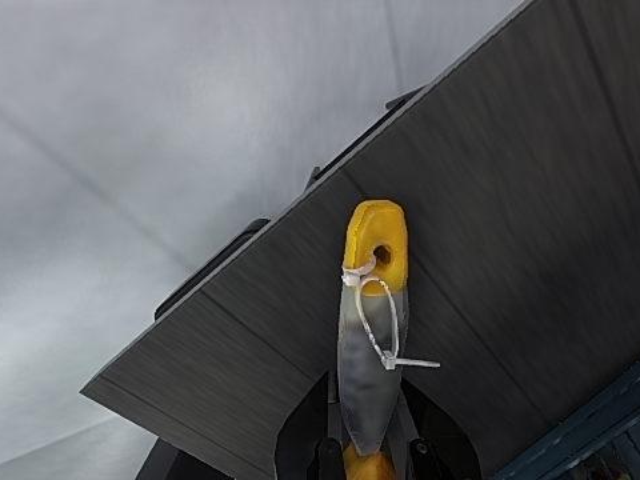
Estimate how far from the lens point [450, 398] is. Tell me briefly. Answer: 5.5 in from the camera.
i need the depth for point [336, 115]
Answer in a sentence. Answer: The depth is 33.7 in.
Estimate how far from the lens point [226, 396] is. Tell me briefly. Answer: Approximately 5.7 in.
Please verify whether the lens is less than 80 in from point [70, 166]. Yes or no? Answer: Yes
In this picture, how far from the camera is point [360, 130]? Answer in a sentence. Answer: It's roughly 34.2 in from the lens.
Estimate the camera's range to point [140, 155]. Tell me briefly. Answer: Close to 37.1 in.
